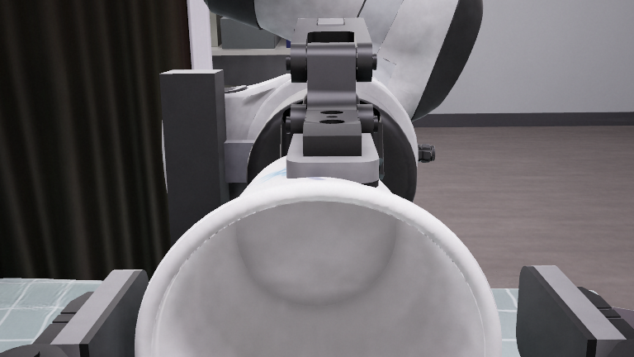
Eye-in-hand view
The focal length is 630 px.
Prompt: How much do the fingers need to go left or right to get in line with point (265, 290)? In m, please. A rough figure will do.
Response: Relative to the jaws, the side-to-side position of point (265, 290) is 0.02m to the left.

Prompt: tcp to point (351, 268) along the approach axis, how far
In m, please. A rough figure will do.
Response: The forward offset of point (351, 268) from the gripper's fingertips along the approach axis is 0.05m.

Prompt: In a straight line, how far is point (309, 262) from the fingertips? In m, please. A rough figure will do.
Response: From the end effector fingertips to point (309, 262) it is 0.05m.

